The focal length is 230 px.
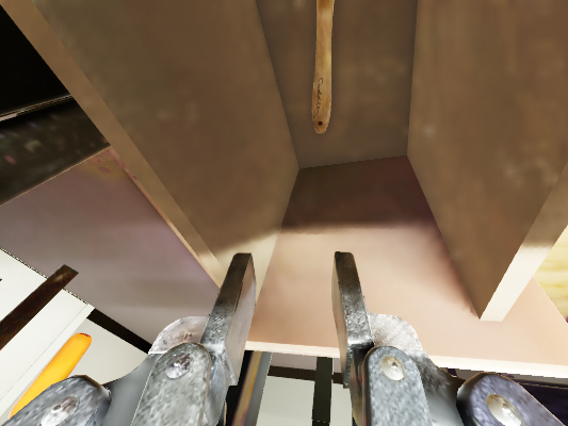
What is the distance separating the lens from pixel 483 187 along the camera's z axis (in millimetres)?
119

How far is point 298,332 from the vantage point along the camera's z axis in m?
0.16

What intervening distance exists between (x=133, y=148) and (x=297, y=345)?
152 mm

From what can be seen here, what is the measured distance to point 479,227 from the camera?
12.7 cm

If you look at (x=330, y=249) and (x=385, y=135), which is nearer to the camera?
(x=330, y=249)

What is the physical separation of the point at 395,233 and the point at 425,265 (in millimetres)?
41

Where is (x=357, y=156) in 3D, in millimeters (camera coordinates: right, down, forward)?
(110, -84, 324)

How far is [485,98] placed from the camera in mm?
111

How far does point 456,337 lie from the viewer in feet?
0.43

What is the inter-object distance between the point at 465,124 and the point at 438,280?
11.1cm

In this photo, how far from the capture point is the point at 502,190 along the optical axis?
0.336 ft

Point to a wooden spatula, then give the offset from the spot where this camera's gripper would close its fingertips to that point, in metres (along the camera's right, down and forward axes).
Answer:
(323, 52), offset (0.038, -0.192, 0.142)

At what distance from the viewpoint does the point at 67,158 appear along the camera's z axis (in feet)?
0.42

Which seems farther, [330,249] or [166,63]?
[330,249]

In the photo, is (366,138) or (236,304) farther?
(366,138)

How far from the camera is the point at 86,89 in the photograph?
0.298ft

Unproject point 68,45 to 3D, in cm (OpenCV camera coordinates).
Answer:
(-7.2, -5.7, 8.3)

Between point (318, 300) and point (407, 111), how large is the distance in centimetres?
25.3
